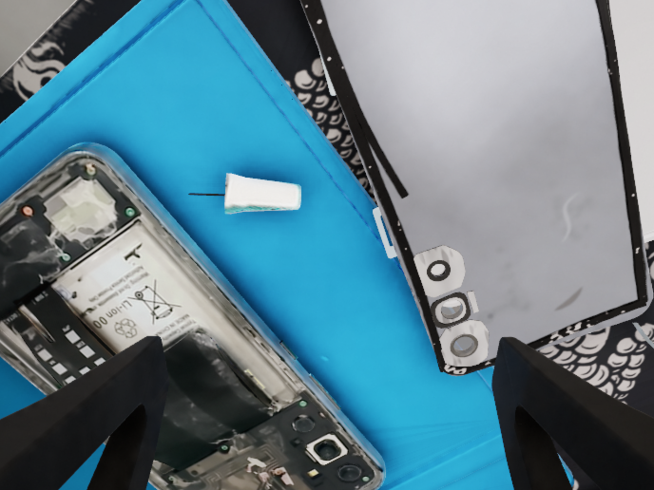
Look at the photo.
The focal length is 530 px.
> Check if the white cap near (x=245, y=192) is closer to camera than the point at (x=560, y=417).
No
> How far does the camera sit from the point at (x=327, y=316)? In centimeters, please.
18.3 cm
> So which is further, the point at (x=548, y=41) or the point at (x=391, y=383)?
The point at (x=391, y=383)
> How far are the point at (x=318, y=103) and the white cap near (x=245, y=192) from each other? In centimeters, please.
3.3 cm
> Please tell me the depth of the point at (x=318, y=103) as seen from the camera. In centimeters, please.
15.4 cm
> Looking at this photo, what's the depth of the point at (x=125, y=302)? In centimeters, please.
17.0 cm
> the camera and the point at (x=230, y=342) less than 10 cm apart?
No
